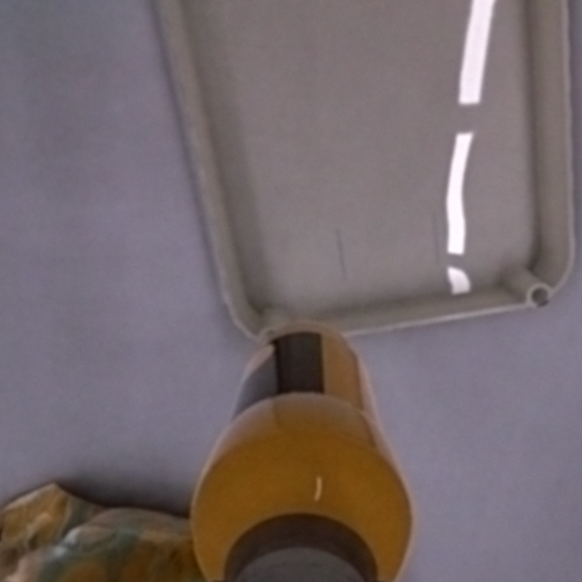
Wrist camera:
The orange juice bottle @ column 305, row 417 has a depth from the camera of 130 mm.
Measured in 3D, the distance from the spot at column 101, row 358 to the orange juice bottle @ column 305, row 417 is 253 mm.
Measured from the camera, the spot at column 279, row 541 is 107 mm away.
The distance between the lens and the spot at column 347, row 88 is 284 mm.
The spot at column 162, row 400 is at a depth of 351 mm.
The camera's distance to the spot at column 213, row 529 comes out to 120 mm.
